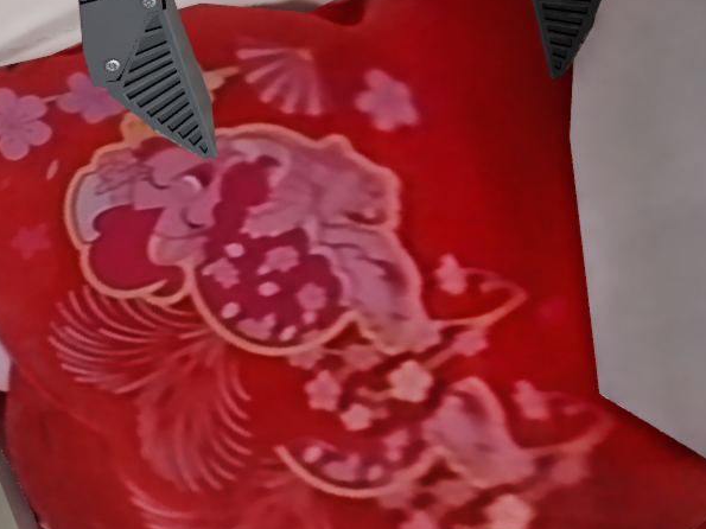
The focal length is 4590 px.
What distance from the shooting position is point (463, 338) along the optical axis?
1.548m

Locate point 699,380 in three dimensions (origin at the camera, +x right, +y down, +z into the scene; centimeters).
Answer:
(11.5, 3.9, 153.2)

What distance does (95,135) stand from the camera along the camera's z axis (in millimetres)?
1574

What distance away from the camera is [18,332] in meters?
1.550

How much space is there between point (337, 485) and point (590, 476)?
3.32 inches

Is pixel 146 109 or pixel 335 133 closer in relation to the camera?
pixel 146 109

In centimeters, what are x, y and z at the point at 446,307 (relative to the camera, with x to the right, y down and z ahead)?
(3.2, 1.5, 155.1)

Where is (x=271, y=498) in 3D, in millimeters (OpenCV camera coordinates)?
(-27, 78, 1531)

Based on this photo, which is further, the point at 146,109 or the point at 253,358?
the point at 253,358

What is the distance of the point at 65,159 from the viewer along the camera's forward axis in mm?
1571

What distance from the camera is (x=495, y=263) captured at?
1.556 m

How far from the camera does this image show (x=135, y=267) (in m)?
1.557

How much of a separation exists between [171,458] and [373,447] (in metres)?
0.068

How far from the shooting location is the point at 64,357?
1.547 meters

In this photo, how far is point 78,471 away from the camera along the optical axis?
1.535 meters

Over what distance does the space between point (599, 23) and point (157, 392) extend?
198 millimetres

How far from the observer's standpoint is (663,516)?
152.9cm

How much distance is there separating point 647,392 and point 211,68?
190 mm

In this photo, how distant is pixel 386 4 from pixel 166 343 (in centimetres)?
14.4

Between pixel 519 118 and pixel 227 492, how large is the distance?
0.544ft
